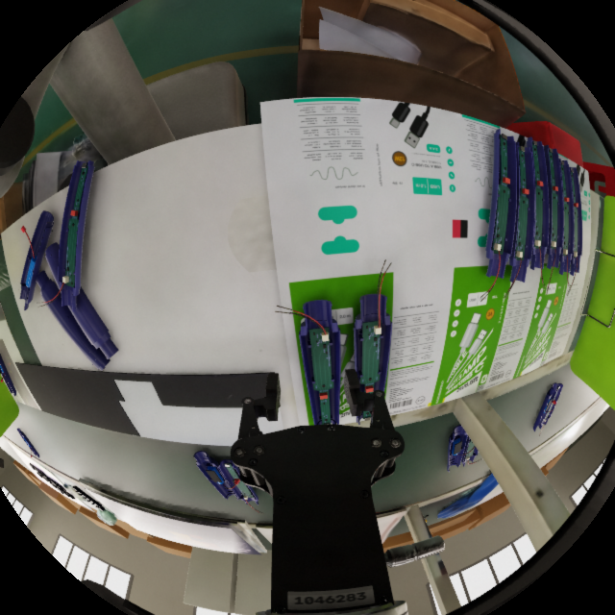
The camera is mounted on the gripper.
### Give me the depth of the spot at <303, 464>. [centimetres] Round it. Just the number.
10

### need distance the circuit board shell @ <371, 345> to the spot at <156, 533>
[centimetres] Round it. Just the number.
105

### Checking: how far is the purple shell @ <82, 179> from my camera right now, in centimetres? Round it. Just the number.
15

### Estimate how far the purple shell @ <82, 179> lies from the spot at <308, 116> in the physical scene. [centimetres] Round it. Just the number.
24

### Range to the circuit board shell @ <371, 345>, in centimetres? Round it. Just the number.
24

